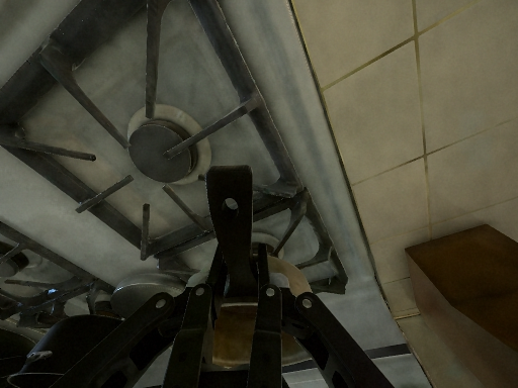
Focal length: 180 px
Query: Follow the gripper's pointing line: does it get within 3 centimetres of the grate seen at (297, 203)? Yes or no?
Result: no
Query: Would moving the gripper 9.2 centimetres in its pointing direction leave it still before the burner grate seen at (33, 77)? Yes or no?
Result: no
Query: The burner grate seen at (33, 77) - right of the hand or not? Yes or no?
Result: no
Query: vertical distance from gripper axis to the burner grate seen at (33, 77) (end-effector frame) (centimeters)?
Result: Looks like 13.0 centimetres up.
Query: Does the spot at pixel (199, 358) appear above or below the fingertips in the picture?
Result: The spot at pixel (199, 358) appears below the fingertips in the picture.
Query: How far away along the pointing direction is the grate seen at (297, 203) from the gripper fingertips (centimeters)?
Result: Estimated 8.5 centimetres.
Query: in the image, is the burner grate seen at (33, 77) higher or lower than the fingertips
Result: The burner grate seen at (33, 77) is higher in the image.
